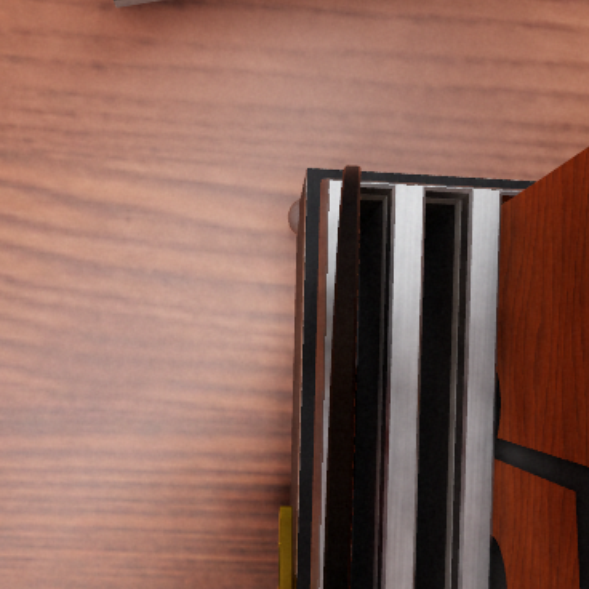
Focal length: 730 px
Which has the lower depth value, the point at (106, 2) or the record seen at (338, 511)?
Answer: The record seen at (338, 511)
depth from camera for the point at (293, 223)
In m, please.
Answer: 0.215 m
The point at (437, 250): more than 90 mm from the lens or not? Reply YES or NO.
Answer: YES
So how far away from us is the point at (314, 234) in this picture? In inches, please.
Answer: 6.8 in
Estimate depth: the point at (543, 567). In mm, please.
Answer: 131 mm
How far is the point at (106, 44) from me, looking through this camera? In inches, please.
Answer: 9.0 in
